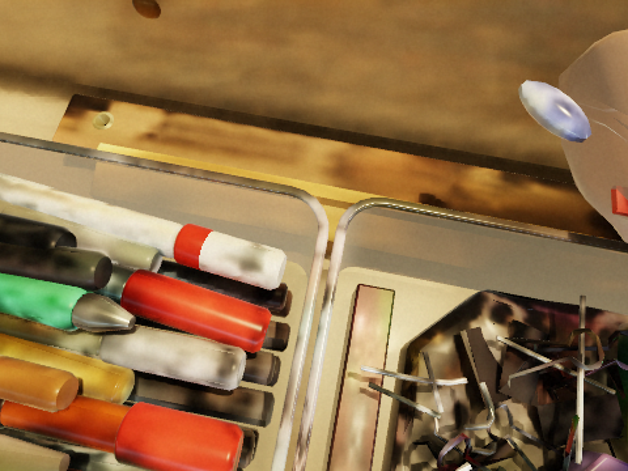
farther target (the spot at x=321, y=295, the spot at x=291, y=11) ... the spot at x=321, y=295
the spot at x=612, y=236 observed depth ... 0.132 m
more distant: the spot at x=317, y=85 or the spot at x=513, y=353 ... the spot at x=317, y=85
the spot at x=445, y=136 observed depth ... 0.151 m
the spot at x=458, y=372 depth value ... 0.112 m
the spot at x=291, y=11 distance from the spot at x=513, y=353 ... 0.108 m
